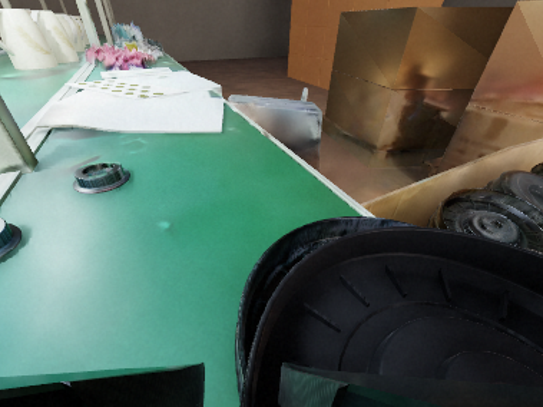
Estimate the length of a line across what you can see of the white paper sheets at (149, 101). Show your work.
Actual size ≈ 35.0 cm
Endpoints: (51, 104), (223, 100)
Size in the image = √((223 - 51)² + (104 - 100)²) = 172 px
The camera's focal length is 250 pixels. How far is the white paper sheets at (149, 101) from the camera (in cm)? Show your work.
Distance = focal length × actual size / size in the image = 250 × 35.0 / 172 = 50.9 cm
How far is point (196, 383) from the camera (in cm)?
6.4
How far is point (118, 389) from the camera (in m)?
0.032
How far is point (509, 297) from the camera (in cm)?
10.6
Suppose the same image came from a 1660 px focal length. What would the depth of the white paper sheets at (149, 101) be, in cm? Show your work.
Distance = focal length × actual size / size in the image = 1660 × 35.0 / 172 = 337.8 cm
